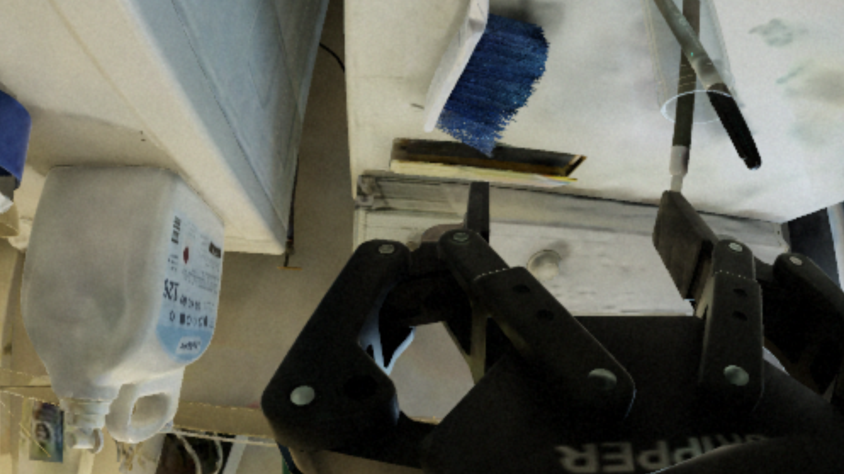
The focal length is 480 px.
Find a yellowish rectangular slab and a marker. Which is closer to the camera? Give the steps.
Yellowish rectangular slab: at (537, 180), depth ≈ 55.9 cm
Marker: at (748, 152), depth ≈ 20.6 cm
Comparison: 20.6 < 55.9
Closer to the camera: marker
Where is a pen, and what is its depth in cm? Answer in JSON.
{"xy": [685, 140], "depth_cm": 23.4}
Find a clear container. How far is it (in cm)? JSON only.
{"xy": [671, 11], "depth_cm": 22.1}
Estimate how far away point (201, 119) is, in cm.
28.0
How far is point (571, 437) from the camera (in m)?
0.071
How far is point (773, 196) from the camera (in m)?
0.637
